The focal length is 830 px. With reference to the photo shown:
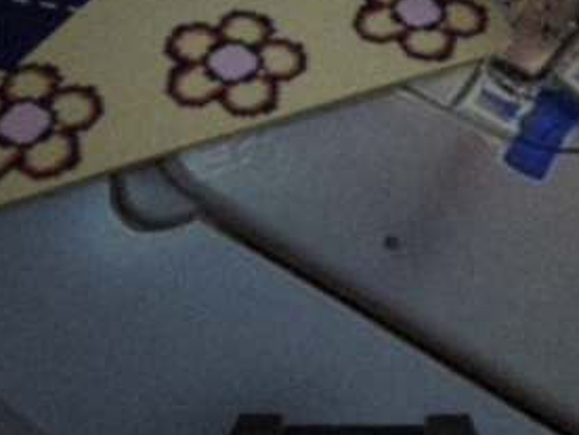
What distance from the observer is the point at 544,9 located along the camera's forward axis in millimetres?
202

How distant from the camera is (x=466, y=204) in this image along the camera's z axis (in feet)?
0.604

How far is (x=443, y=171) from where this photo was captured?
189mm

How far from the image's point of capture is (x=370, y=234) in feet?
0.591

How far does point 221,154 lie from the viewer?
0.632ft

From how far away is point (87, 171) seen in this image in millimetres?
187

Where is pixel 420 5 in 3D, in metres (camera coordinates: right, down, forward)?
(0.034, -0.054, 0.214)

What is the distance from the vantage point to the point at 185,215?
7.22 inches

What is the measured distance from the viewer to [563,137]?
194 mm

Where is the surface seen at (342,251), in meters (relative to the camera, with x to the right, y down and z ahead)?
(0.012, 0.007, 0.178)

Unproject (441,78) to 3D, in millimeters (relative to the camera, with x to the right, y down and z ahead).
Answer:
(38, -34, 204)

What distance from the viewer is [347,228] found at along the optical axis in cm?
18.1
